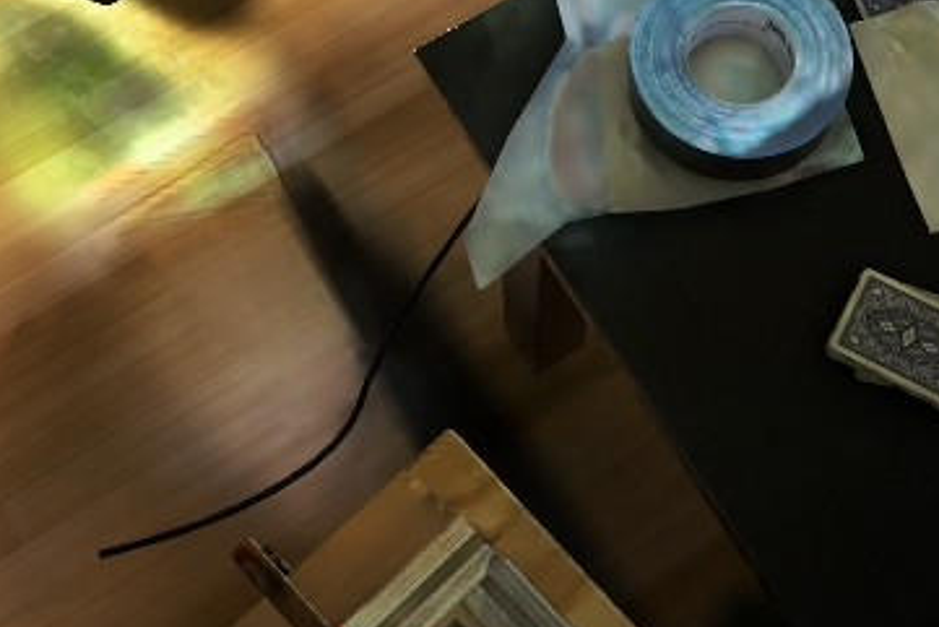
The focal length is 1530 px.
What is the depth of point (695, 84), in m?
1.052
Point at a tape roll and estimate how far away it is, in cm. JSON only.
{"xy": [656, 45], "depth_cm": 106.3}
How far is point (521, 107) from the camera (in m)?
1.101
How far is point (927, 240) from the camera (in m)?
1.060
